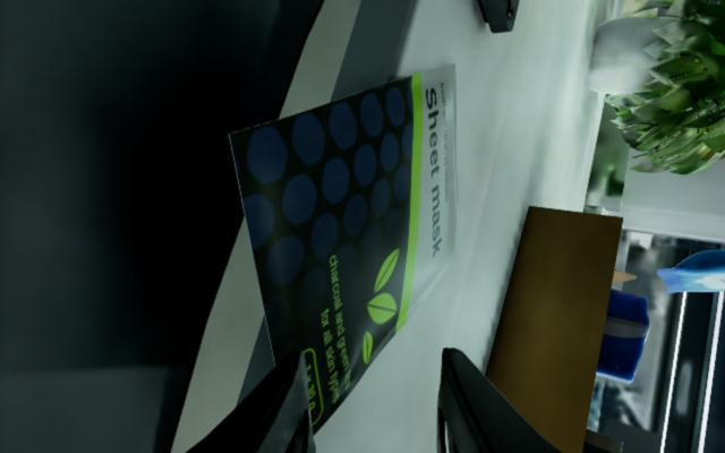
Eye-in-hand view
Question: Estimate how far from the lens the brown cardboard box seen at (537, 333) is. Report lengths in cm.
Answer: 41.4 centimeters

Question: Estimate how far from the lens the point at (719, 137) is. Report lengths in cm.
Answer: 67.3 centimeters

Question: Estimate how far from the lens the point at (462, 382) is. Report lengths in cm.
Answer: 7.9 centimeters

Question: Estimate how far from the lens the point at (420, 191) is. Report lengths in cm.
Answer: 20.5 centimeters

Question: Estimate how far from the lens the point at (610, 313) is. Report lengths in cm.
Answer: 46.9 centimeters

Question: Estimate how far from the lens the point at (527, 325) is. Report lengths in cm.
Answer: 42.1 centimeters

